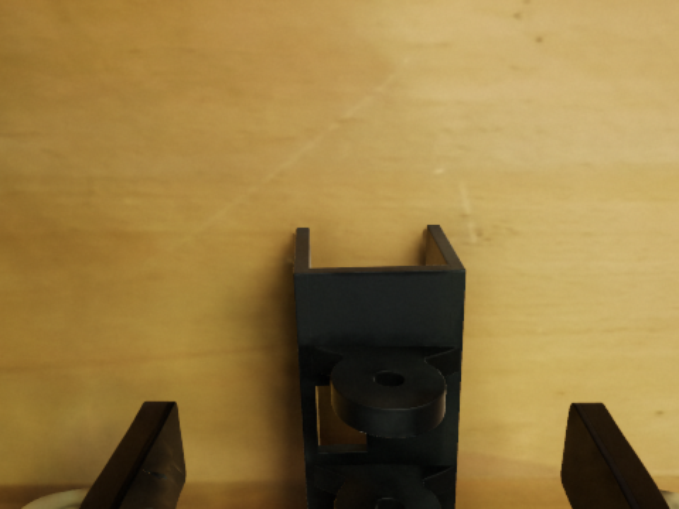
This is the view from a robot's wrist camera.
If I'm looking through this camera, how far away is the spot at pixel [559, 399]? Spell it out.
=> Seven inches.
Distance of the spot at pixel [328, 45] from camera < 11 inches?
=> Yep.
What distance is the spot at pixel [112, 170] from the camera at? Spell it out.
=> Seven inches.
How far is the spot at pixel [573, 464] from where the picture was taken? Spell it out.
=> Five inches.
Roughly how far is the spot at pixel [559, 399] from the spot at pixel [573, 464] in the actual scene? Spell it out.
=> Two inches.
